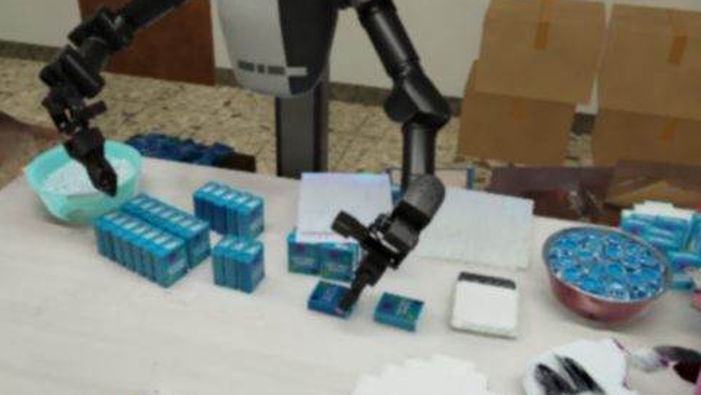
Weighing the point at (125, 160) against the point at (413, 87) for camera distance, the nearer is the point at (413, 87).
From the lens, the holographic sheets at (496, 239) is about 1.93 m away.
The real-world distance between the holographic sheets at (496, 239) and the point at (125, 160) is approximately 1.11 m.
The point at (152, 155) appears at a camera distance of 2.58 m.
The point at (201, 199) sits 1.90 m from the camera.
From the viewpoint of this photo, the point at (692, 227) is 1.90 m away.
In this image, the depth of the point at (334, 264) is roughly 1.74 m.
The point at (185, 227) has a depth from the camera of 1.77 m.
